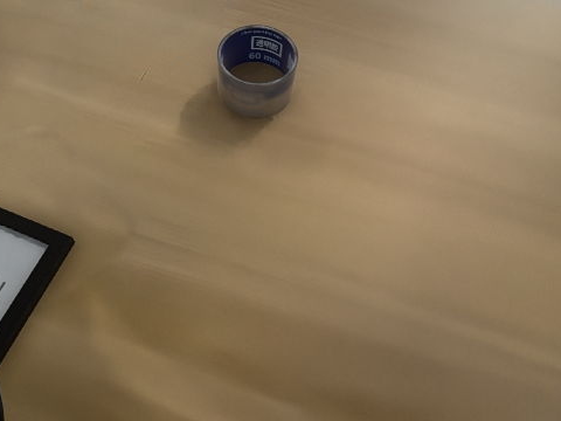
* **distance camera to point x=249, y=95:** 53 cm.
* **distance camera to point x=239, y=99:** 54 cm.
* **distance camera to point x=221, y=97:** 57 cm.
